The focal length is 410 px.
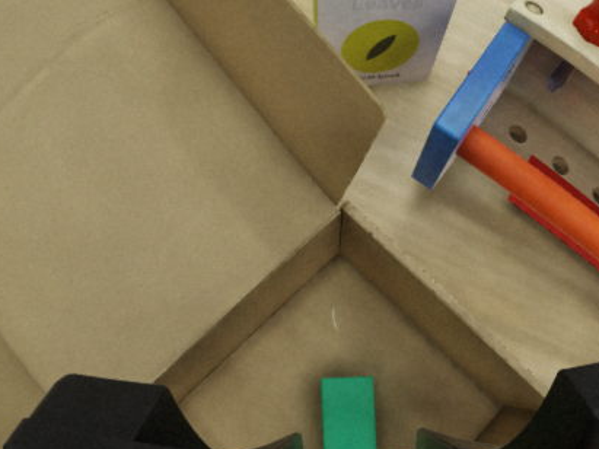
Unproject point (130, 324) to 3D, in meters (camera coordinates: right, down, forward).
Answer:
(-0.074, 0.043, 0.163)

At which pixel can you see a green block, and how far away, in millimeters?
(357, 419), 197 millimeters

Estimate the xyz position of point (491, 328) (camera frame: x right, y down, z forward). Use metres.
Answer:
(0.118, 0.065, 0.225)

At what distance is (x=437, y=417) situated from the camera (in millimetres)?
207

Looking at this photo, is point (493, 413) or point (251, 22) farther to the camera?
point (493, 413)

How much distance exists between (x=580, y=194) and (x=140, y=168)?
28.1cm

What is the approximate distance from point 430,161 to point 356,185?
0.070 meters

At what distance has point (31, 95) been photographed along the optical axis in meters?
0.159

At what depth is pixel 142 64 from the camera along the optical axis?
168 millimetres

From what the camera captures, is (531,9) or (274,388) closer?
(531,9)

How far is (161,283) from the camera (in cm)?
16.7

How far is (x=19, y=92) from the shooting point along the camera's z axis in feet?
0.516

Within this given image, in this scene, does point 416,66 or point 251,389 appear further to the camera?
point 416,66

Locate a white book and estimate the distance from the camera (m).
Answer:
(388,22), 0.227 m

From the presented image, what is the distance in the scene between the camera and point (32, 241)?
15.6cm

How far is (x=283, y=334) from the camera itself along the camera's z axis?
0.755 feet

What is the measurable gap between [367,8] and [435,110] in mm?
101

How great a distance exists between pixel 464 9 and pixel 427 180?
22.2 cm

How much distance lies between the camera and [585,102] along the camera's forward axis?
22.6cm
